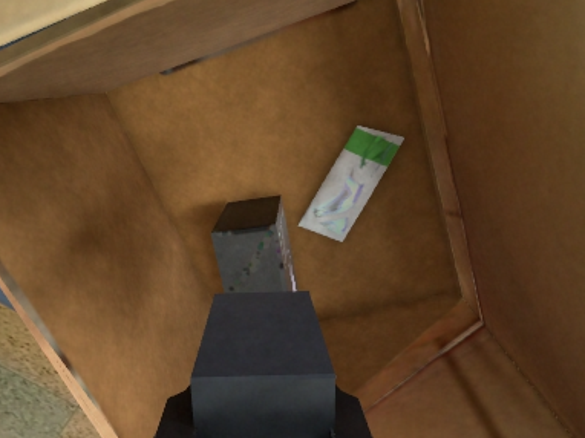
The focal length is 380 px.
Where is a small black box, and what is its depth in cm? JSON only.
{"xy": [236, 405], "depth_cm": 12.2}
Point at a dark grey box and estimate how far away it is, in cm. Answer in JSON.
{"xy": [238, 247], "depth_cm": 40.0}
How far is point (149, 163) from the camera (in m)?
0.477
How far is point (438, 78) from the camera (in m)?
0.338
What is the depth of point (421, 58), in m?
0.365
